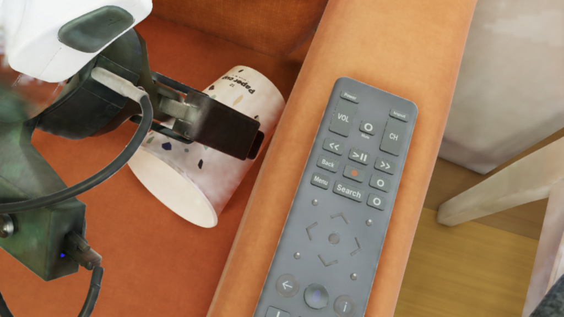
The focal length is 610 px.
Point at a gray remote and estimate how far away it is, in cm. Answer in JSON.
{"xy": [361, 124], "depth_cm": 29.4}
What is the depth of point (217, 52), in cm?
53.0
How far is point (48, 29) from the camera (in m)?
0.268
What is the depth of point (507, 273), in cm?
98.7
